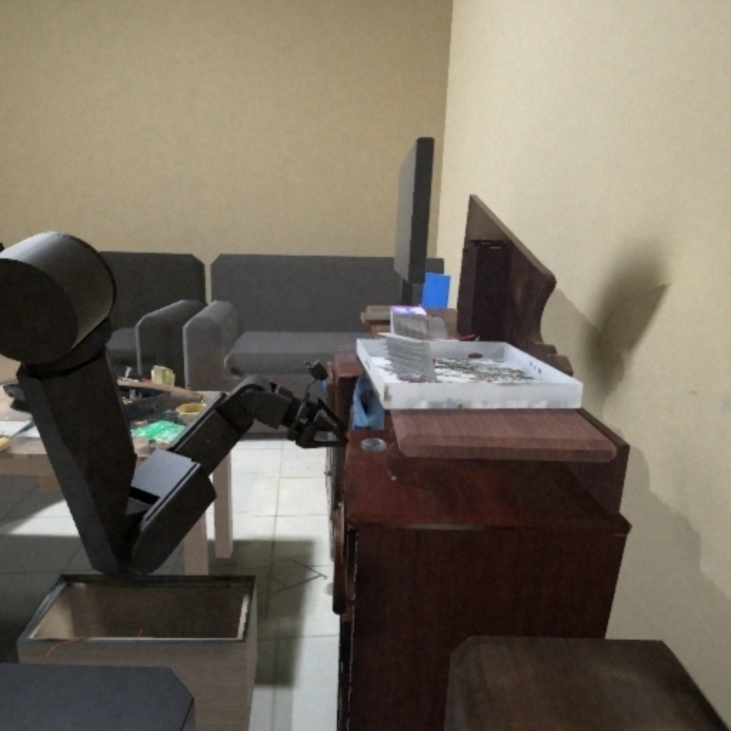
* **camera-to-flat tan board near column 167, row 376 distance:** 5ft
* **camera-to-dark cabinet door near column 330, row 471 distance:** 5ft
* **camera-to-black upright box near column 491, row 277 distance:** 4ft
